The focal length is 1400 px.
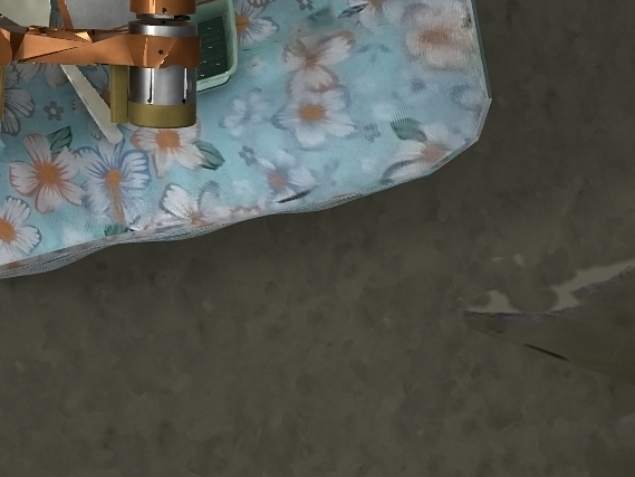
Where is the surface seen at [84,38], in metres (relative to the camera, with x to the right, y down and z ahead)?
(-0.161, -0.138, 0.975)

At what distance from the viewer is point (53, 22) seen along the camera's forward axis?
1.385m

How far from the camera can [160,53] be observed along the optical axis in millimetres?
968

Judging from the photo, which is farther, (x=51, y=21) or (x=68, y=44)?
(x=51, y=21)

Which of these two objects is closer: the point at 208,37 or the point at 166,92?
the point at 166,92

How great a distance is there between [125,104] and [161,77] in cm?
3.9

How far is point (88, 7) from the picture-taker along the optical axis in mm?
1109

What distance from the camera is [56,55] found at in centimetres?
97.7

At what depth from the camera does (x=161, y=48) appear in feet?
3.180

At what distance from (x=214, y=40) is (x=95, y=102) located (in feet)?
0.436

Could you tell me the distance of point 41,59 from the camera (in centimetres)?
97.8

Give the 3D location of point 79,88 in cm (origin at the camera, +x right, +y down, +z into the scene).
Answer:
(-23.1, -14.5, 137.0)

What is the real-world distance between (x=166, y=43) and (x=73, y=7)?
0.171m

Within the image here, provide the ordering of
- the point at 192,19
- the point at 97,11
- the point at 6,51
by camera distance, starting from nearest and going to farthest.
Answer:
the point at 6,51 → the point at 97,11 → the point at 192,19

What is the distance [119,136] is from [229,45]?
15.1 centimetres

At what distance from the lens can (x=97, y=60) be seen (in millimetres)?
979

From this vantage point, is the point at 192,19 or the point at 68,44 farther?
the point at 192,19

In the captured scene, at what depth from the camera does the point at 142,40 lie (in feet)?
3.178

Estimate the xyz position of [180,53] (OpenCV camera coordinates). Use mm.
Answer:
(-95, -128, 974)

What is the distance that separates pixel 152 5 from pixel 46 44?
7.9cm

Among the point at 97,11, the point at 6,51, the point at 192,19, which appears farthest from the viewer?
the point at 192,19

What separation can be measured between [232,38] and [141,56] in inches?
12.00

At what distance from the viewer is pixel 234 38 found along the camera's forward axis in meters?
1.257
